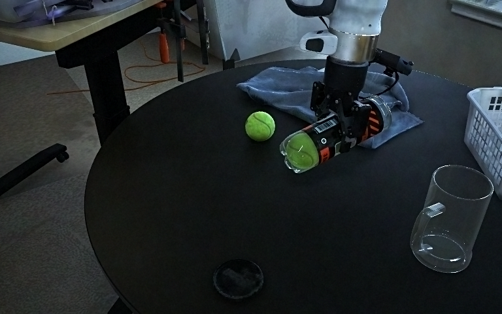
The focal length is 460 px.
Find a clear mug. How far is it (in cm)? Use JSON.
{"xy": [438, 219], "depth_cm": 69.2}
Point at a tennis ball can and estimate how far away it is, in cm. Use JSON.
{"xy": [319, 148], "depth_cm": 84.0}
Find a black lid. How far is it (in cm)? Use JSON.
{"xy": [238, 285], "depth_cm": 71.2}
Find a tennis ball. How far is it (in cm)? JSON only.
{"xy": [265, 123], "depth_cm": 101.2}
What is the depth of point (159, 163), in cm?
98.9
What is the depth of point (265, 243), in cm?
79.4
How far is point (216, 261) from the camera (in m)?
0.760
